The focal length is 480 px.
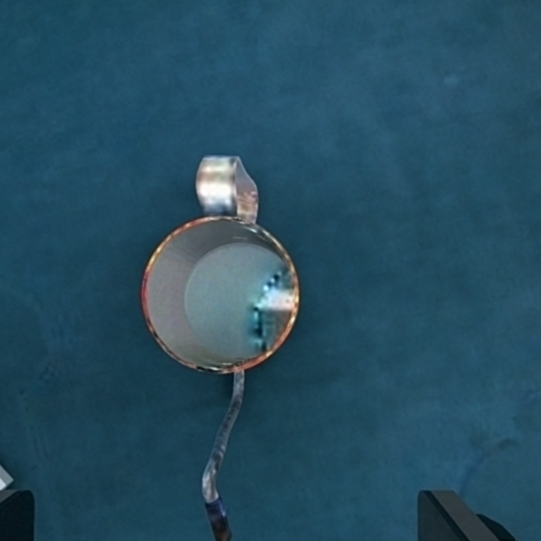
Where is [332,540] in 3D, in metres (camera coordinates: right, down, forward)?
(0.035, 0.151, 0.264)

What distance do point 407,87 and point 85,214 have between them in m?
0.20

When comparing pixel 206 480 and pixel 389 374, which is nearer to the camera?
pixel 206 480

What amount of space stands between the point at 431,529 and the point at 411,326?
184 mm

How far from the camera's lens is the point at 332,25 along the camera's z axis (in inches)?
11.21

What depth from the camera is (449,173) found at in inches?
10.88

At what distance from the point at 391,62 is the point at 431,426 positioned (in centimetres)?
21.1

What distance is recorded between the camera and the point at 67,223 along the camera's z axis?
0.28 meters

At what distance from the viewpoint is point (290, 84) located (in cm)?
28.3

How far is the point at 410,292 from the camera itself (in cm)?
27.2

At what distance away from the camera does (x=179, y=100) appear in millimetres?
285

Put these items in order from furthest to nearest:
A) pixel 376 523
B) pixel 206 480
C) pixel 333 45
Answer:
pixel 333 45, pixel 376 523, pixel 206 480

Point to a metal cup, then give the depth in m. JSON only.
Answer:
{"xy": [227, 265], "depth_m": 0.276}

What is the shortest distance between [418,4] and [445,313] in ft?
0.60

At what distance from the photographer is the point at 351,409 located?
269mm

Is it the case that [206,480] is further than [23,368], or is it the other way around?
[23,368]

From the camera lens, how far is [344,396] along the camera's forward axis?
26.9 cm

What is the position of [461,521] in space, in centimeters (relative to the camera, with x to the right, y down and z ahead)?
(3.5, 4.6, 8.6)
